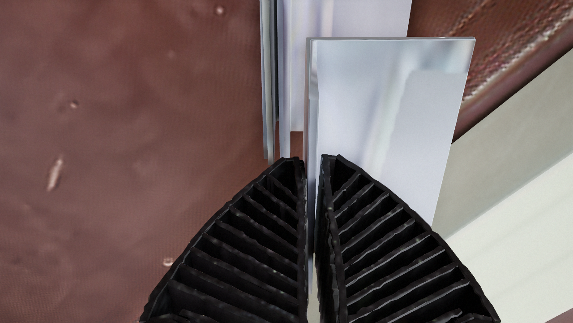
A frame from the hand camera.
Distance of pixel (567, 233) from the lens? From the viewpoint of this photo, pixel (567, 233) is 17 cm away.
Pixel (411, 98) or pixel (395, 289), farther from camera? Between pixel (411, 98) and pixel (395, 289), the greater distance from the camera belongs to pixel (411, 98).
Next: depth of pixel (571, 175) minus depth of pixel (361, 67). In this image, pixel (571, 175) is behind pixel (361, 67) by roughly 3 cm.
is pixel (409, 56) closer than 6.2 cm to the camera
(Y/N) N
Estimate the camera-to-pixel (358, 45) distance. The camera is separated from pixel (358, 45) by 12 cm.
